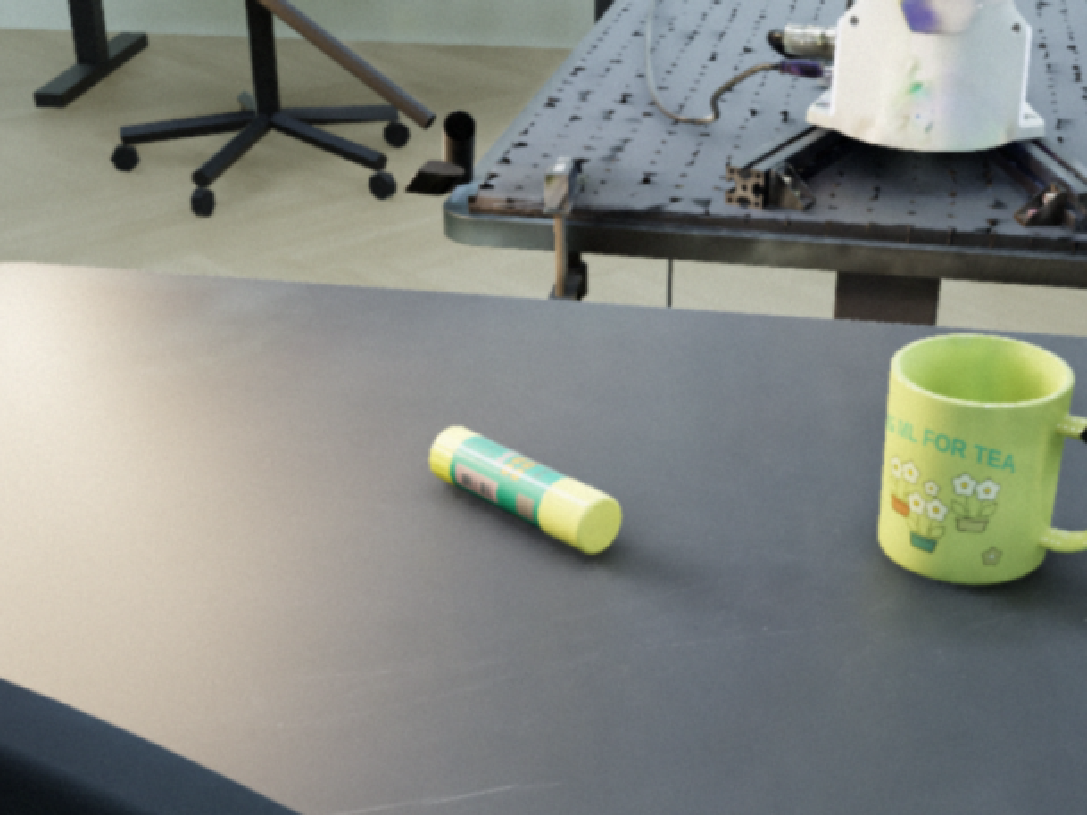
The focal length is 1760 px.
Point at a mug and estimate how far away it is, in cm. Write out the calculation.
Location: (964, 389)
Edges: (1000, 582), (1018, 340)
Size in pixels = sqrt((1018 - 1000)^2 + (582 - 340)^2) = 243 px
Real size: about 12.1 cm
Distance = focal length * real size / size in pixels = 1760 * 12.1 / 243 = 87.6 cm
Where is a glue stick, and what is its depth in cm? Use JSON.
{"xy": [498, 469], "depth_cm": 89.3}
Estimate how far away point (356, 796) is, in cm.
70.1
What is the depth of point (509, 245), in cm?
133.9
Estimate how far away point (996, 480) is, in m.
0.822
